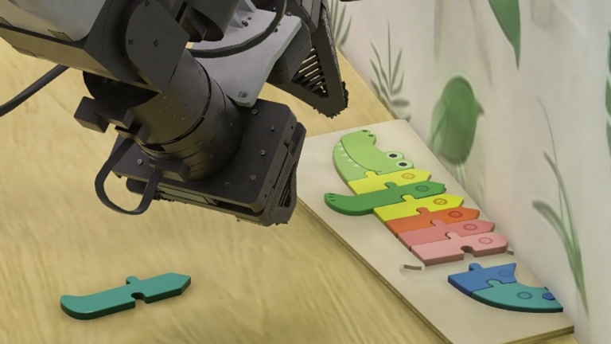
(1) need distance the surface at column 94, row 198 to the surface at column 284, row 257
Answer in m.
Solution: About 0.16 meters
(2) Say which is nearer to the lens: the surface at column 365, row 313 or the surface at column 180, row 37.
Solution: The surface at column 180, row 37
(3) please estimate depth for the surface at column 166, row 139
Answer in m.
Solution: About 1.19 meters
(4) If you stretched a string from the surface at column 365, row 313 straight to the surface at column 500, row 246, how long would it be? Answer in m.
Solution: About 0.12 meters
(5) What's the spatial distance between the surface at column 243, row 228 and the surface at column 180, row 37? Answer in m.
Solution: About 0.36 meters
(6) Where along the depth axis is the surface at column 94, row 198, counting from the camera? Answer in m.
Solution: About 1.51 meters
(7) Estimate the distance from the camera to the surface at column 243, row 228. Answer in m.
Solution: About 1.47 meters
